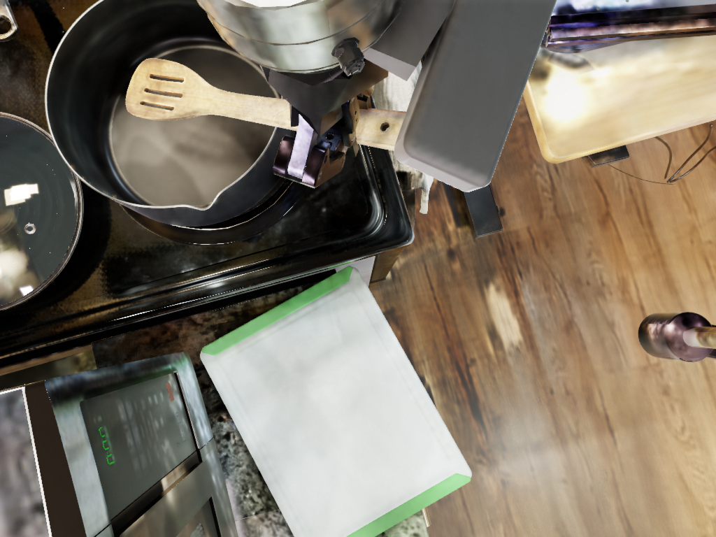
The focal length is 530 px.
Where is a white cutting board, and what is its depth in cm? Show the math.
Location: (342, 394)
Endpoints: (273, 308), (394, 525)
Size in pixels = √((394 − 273)² + (525 − 308)²) = 248 px
True size ≈ 26.7 cm
Distance from the camera = focal length × true size ÷ size in pixels = 530 × 26.7 ÷ 248 = 57.1 cm
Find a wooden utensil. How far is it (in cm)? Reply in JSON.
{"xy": [201, 101], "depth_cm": 45.8}
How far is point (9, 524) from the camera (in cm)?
30.0
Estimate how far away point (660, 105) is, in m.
0.695
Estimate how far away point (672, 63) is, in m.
0.700
